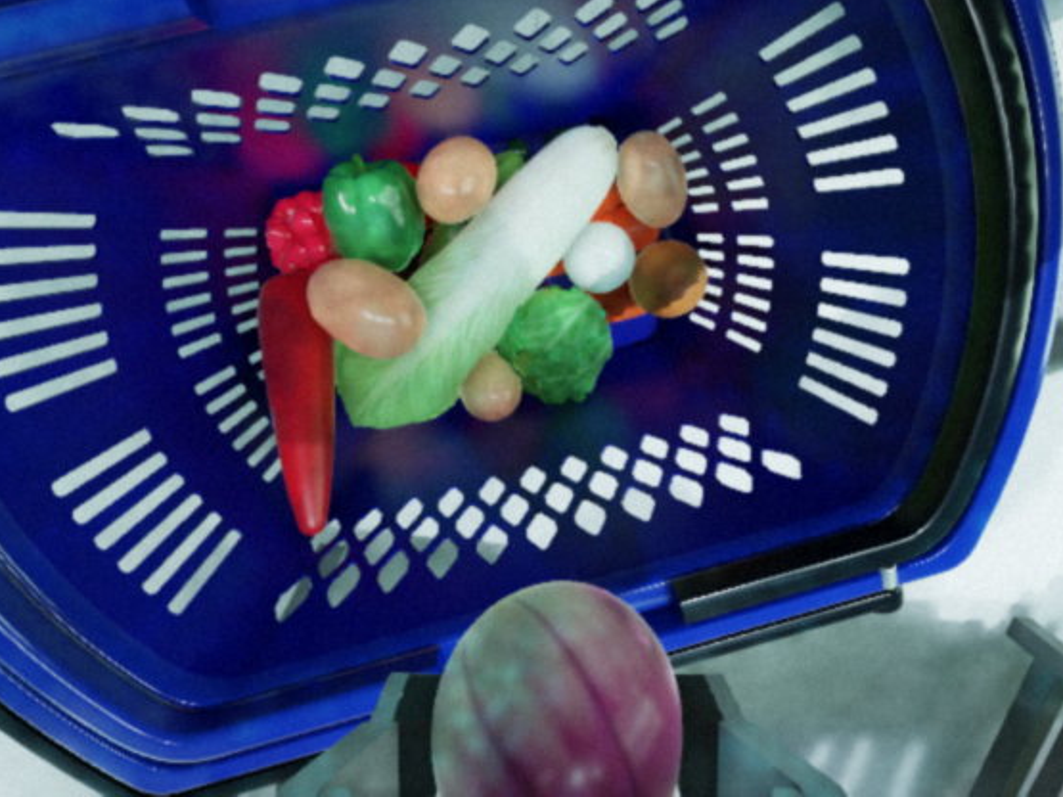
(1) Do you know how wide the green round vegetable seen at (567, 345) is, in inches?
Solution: 3.2 inches.
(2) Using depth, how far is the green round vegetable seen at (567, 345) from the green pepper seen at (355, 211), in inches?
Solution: 7.1 inches.
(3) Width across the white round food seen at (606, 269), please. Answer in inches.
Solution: 2.1 inches.
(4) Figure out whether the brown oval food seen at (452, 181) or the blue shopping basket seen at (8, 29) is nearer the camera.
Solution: The blue shopping basket.
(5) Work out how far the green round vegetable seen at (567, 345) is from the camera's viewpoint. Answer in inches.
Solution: 15.6 inches.
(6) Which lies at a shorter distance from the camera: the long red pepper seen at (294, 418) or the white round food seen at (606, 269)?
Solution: The long red pepper.
